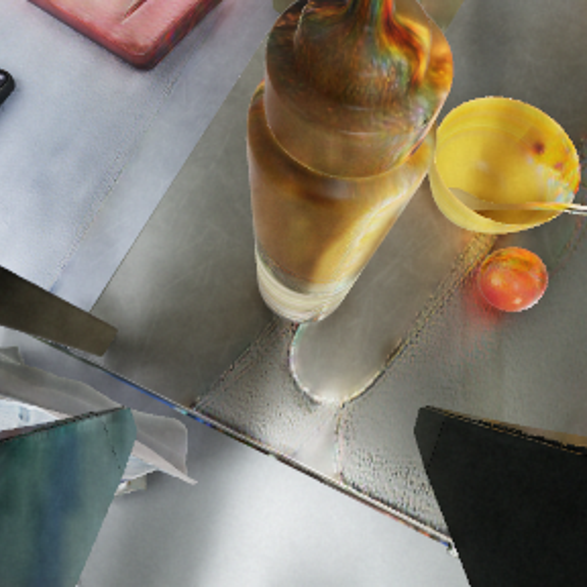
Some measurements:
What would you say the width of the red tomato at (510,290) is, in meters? 0.05
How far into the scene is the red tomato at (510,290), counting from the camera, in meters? 0.30
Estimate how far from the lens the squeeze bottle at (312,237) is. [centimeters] 16
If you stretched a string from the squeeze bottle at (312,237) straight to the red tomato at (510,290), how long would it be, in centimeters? 21
